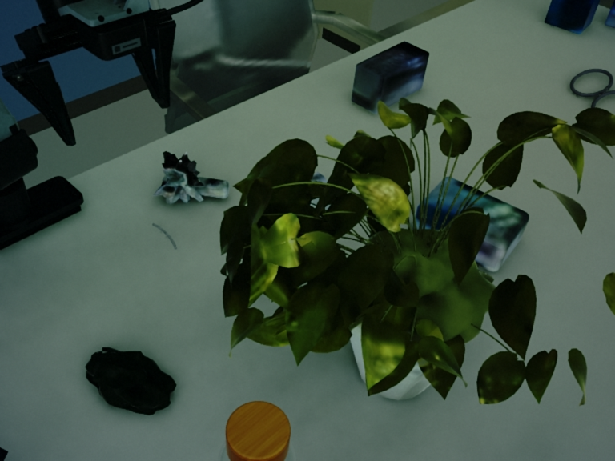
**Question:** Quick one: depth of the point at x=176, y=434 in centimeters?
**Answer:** 71.1cm

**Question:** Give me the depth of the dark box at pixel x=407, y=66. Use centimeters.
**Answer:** 120.2cm

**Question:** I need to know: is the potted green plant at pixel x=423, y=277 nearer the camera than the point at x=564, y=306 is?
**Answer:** yes

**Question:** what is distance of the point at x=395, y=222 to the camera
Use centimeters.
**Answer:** 57.9cm

